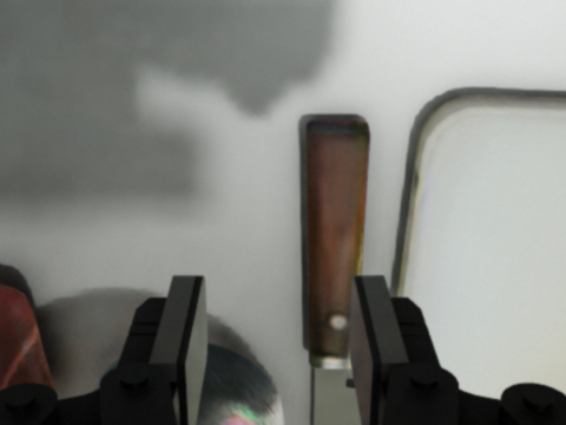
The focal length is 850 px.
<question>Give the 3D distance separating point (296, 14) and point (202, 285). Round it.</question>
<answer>roughly 11 cm</answer>
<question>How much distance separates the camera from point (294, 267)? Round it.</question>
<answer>roughly 31 cm</answer>
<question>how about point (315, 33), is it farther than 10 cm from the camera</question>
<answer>yes</answer>
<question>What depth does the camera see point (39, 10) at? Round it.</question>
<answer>roughly 26 cm</answer>
